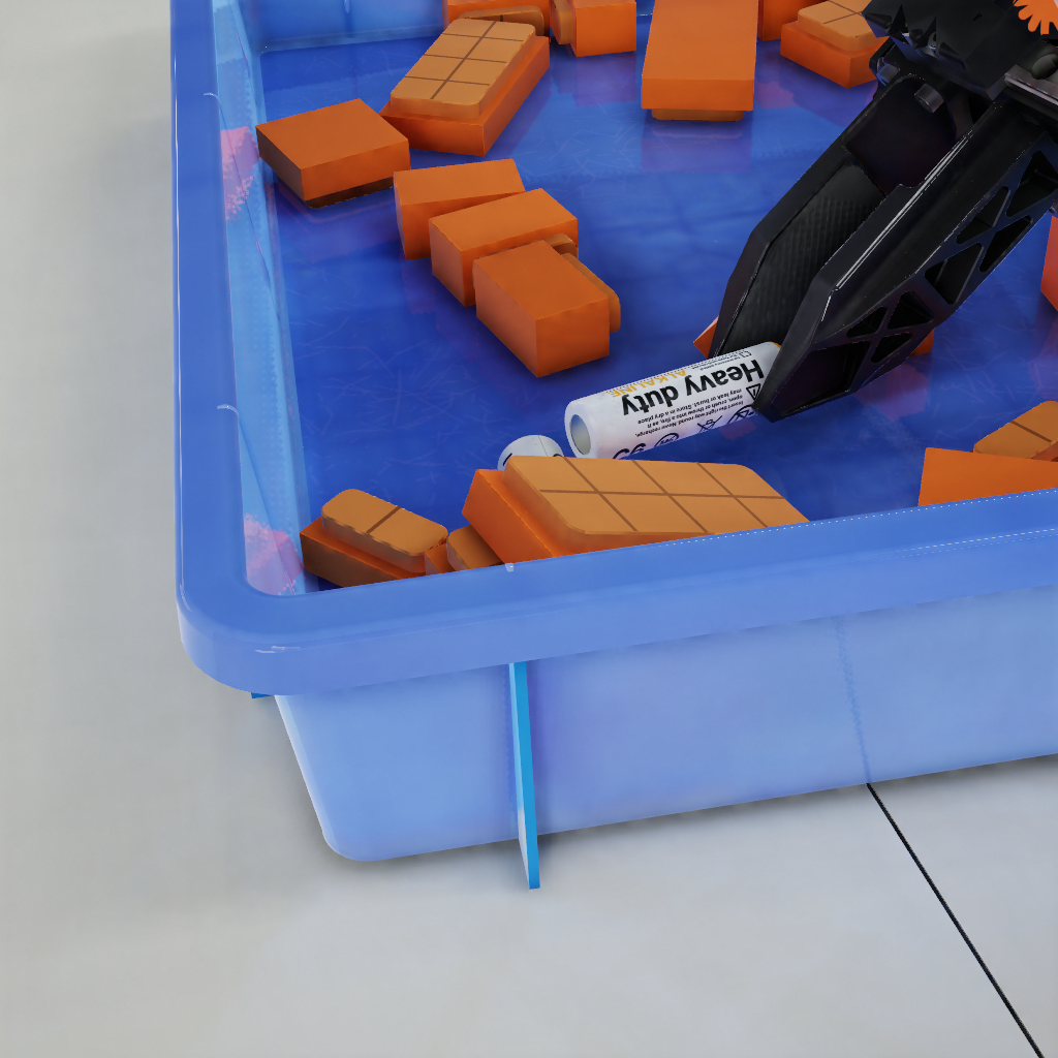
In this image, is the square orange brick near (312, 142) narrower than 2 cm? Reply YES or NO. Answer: NO
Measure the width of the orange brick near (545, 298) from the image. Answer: about 3.2 cm
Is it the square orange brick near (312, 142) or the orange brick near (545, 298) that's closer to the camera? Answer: the orange brick
